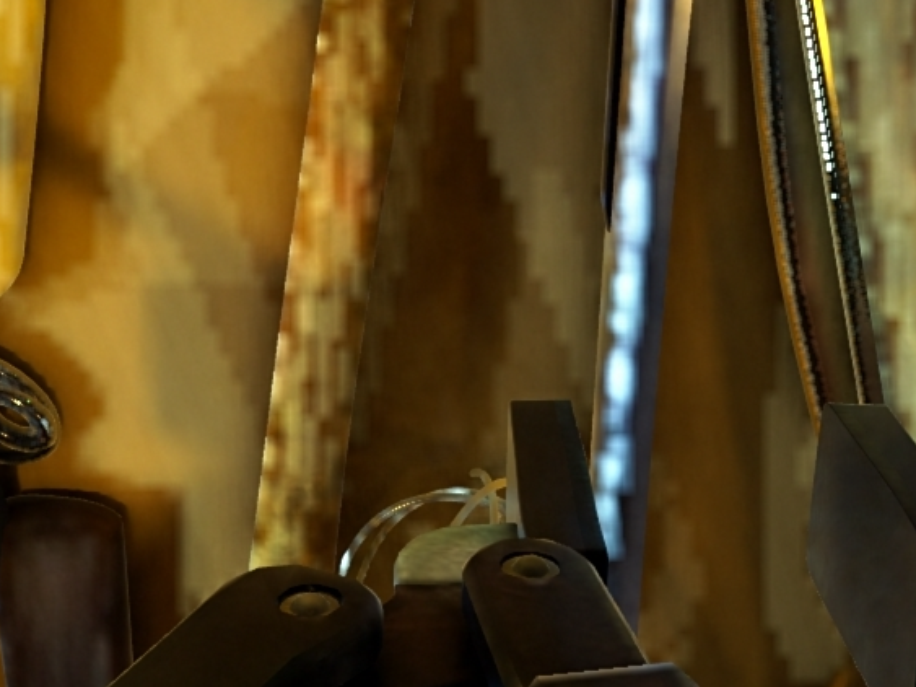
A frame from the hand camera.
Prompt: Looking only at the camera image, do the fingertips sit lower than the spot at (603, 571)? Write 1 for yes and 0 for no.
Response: 0.

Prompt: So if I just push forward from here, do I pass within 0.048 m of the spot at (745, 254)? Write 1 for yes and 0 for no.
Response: 1

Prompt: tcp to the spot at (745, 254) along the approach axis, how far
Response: 69 mm from the fingertips.

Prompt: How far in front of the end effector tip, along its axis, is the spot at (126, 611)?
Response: Still 67 mm.

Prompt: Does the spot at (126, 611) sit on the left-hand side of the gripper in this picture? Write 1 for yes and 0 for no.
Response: 1

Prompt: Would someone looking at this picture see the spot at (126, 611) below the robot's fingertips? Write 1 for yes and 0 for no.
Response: 1.

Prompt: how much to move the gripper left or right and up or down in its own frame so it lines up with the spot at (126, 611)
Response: Shift 81 mm to the left and 56 mm down.

